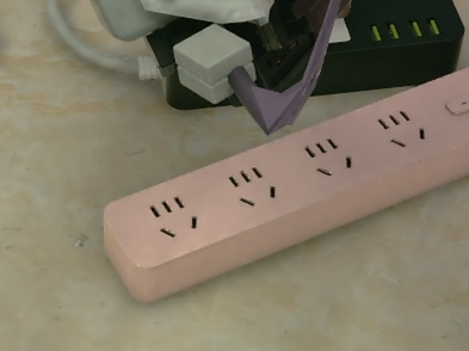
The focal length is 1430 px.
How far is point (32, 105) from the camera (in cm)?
76.3
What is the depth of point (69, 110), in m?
0.76
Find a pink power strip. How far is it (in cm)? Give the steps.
Pixel: (437, 146)
Edges: (291, 133), (328, 231)
Size in the image = √((328 − 291)² + (231 − 133)²) = 105 px
True size ≈ 5.1 cm
Distance = focal length × true size ÷ size in the image = 1430 × 5.1 ÷ 105 = 69.5 cm
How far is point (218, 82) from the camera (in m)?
0.42
